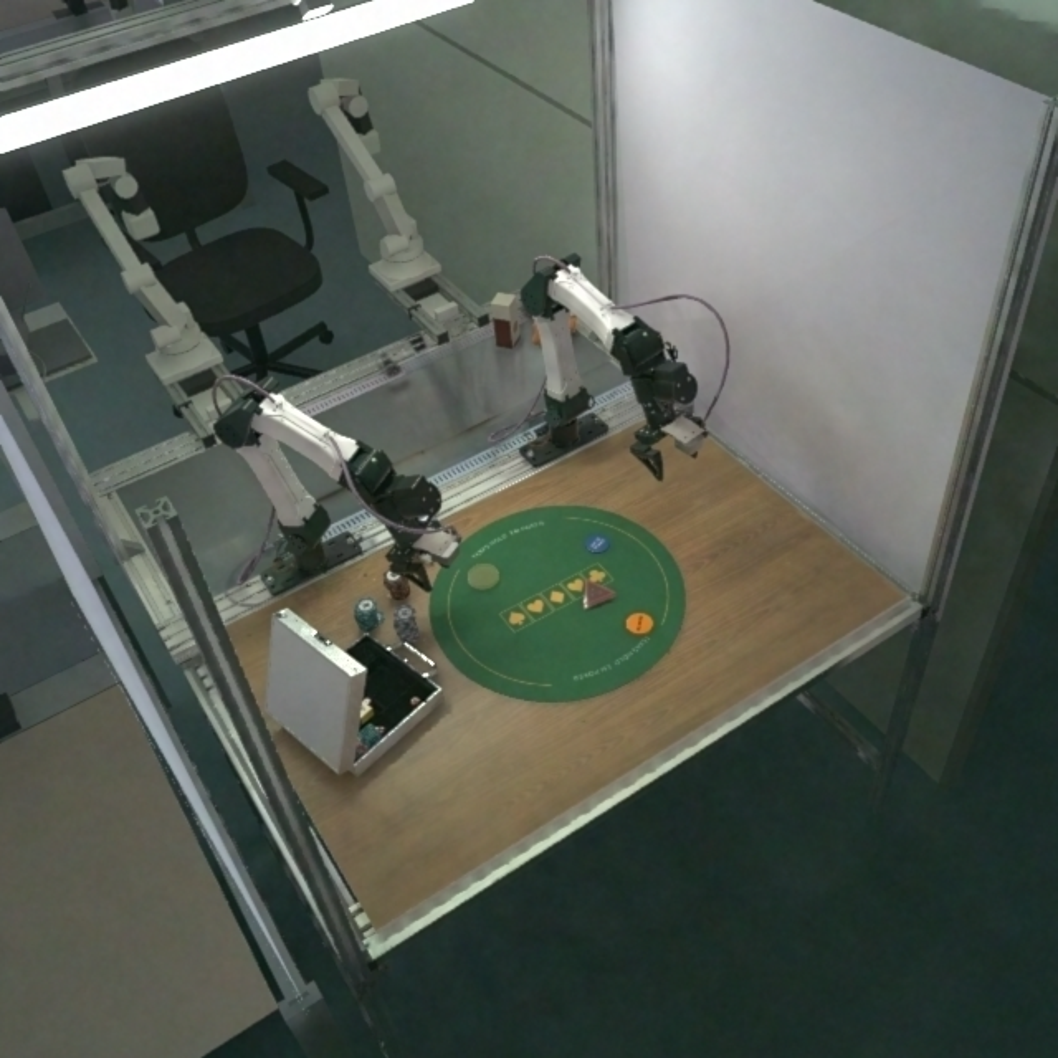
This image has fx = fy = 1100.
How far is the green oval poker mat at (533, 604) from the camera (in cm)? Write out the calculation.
True span ≈ 48.4 cm
Edges: (429, 604), (686, 604)
Span in the image = 686 − 429 = 257 px
Distance from the camera = focal length × true span / span in the image = 1100 × 48.4 / 257 = 207.2 cm
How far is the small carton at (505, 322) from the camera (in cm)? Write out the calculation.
True span ≈ 13.4 cm
Edges: (502, 292), (508, 348)
Span in the image = √((508 − 502)² + (348 − 292)²) = 56 px
Distance from the camera = focal length × true span / span in the image = 1100 × 13.4 / 56 = 263.2 cm
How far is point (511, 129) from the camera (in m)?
2.956
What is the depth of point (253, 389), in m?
1.920
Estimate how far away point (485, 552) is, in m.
2.190
